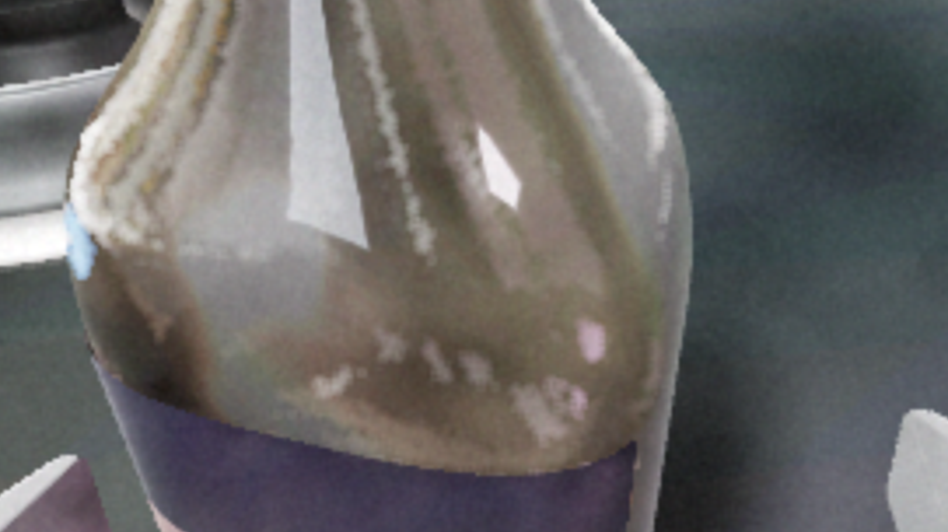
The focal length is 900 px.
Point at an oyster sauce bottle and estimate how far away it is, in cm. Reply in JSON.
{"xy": [421, 512], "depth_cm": 9.1}
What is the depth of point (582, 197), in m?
0.08
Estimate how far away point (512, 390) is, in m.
0.08
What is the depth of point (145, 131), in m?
0.08
